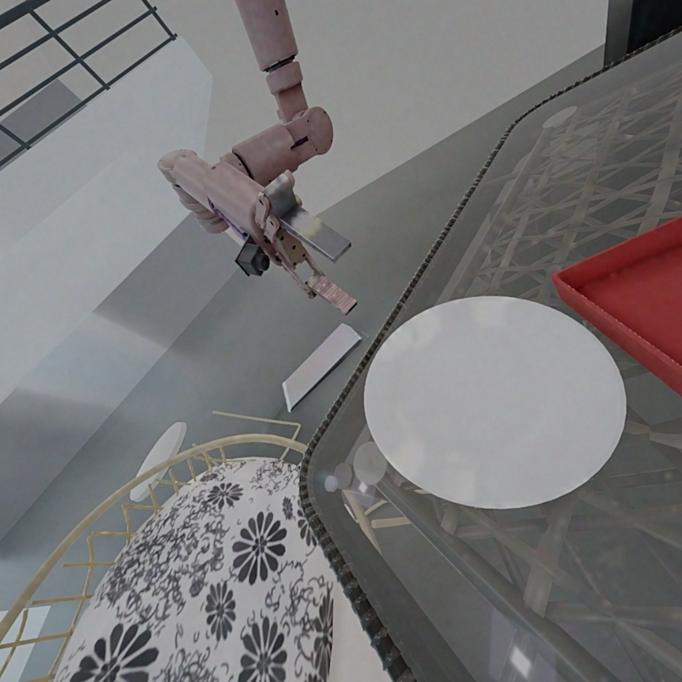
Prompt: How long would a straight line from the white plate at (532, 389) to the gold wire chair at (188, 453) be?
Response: approximately 53.0 cm

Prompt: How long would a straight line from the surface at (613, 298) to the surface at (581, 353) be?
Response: approximately 5.3 cm

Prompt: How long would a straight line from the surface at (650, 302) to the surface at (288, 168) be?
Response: approximately 47.3 cm

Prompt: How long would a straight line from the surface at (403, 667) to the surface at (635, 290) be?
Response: approximately 24.7 cm

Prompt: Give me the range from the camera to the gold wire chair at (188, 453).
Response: approximately 40.6 cm

